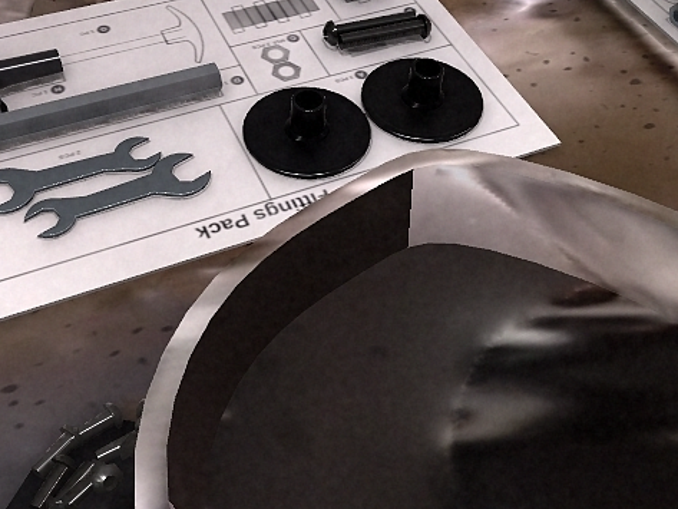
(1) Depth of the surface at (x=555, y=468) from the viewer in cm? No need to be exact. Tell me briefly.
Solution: Approximately 28 cm.
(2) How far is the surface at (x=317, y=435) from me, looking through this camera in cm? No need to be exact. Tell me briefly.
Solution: 29 cm.
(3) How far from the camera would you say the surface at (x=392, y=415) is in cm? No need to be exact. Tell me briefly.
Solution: I'd estimate 29 cm.
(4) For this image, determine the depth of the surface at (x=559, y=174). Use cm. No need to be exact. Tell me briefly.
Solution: 33 cm from the camera.
